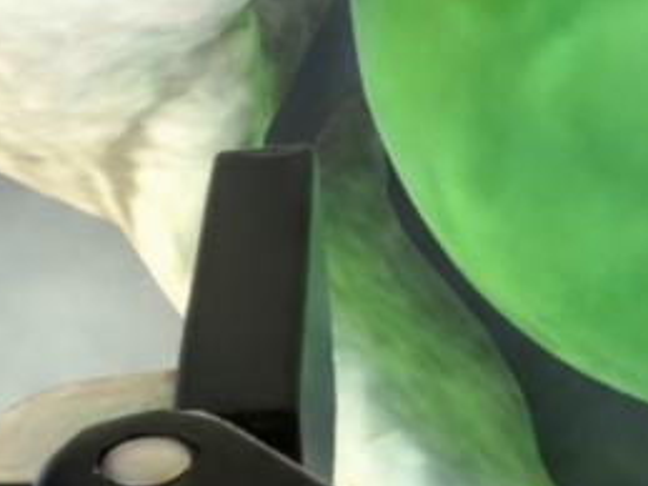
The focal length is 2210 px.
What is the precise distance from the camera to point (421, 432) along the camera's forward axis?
19.5 centimetres

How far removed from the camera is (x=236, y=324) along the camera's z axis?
130 mm

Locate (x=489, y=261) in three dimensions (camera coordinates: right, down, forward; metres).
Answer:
(0.014, 0.002, 0.185)

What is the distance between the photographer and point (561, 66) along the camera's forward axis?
16.6 centimetres

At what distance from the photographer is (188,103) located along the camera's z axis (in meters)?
0.19

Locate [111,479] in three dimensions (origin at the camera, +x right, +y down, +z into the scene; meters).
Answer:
(-0.011, 0.012, 0.113)

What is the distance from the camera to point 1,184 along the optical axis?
0.802 ft

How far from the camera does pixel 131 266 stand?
0.24 m

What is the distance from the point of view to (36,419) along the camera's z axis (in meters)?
0.13

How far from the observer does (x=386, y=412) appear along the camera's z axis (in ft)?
0.64

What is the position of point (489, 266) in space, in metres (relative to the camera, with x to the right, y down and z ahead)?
(0.014, 0.002, 0.185)

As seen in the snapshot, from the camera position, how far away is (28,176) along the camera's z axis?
208 millimetres
